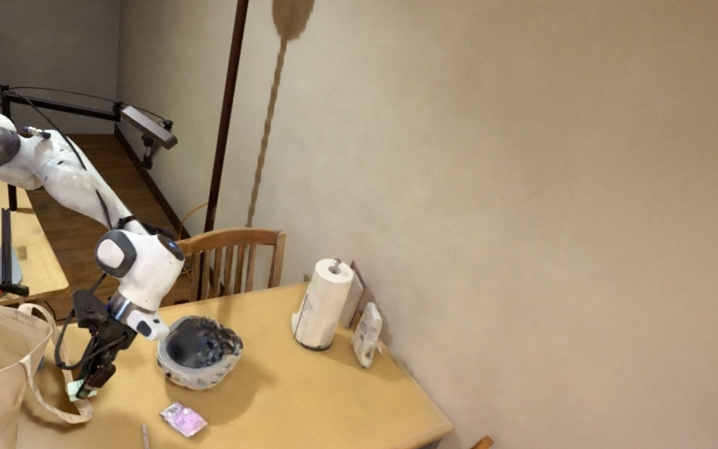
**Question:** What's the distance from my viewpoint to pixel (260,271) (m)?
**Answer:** About 2.63 meters.

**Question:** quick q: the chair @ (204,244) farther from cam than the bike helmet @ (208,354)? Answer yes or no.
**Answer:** yes

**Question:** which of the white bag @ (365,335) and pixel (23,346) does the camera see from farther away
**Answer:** The white bag @ (365,335), it's more distant.

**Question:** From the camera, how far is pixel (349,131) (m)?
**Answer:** That's 1.98 meters.

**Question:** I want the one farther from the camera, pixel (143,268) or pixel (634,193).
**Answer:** Pixel (634,193) is the more distant one.

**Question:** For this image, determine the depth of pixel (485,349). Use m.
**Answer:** It's 1.59 meters away.

